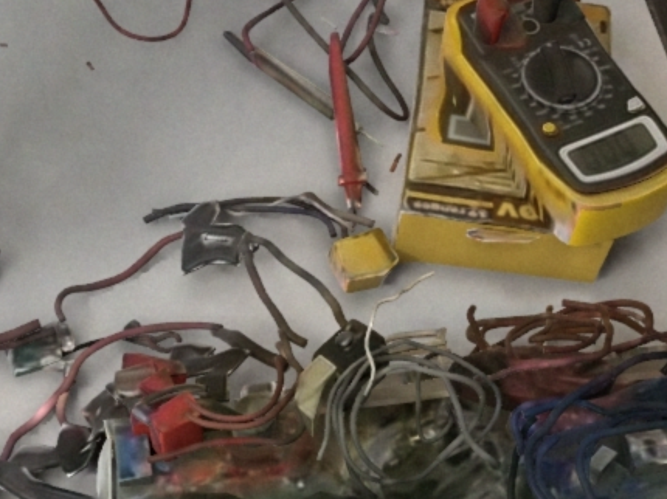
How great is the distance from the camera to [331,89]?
738 mm

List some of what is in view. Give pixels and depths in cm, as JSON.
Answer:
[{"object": "long dark cable", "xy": [14, 333], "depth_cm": 65.1}, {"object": "yellow multimeter", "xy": [570, 120], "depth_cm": 66.2}]

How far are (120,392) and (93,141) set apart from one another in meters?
0.191

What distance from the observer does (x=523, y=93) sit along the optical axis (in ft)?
2.198

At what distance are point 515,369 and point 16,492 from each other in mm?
233

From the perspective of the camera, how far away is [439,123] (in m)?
0.705

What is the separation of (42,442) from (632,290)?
31.2 centimetres

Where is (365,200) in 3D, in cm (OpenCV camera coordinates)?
(1.7, -2.7, 73.1)

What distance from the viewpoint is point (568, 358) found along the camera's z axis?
1.927 ft

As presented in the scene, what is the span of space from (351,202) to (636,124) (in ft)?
0.516

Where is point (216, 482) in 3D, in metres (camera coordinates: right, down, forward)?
(-0.052, 0.105, 0.602)

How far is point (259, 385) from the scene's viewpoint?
0.627 meters

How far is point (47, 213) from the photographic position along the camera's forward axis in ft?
2.353

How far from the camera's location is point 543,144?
65.3 centimetres

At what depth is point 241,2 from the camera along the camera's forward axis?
0.805m
